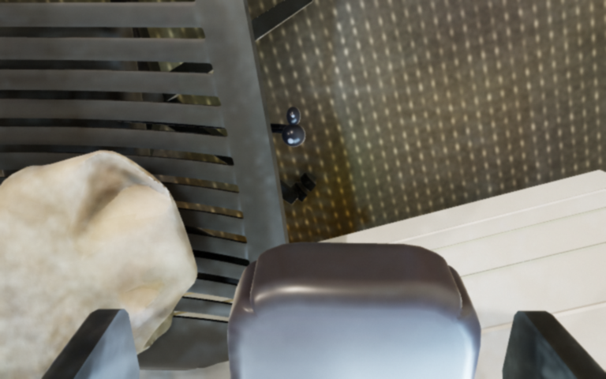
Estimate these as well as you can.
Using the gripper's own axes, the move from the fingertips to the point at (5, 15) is 240 millimetres left, 85 millimetres up and 260 millimetres forward.
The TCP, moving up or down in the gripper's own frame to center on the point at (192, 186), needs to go 59 millimetres down.
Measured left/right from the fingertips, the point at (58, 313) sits 193 millimetres left.
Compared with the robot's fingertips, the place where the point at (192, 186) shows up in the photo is higher.
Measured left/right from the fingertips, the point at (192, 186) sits 104 millimetres left.
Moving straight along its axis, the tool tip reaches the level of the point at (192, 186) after 257 millimetres.
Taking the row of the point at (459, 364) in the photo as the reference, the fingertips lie above it.
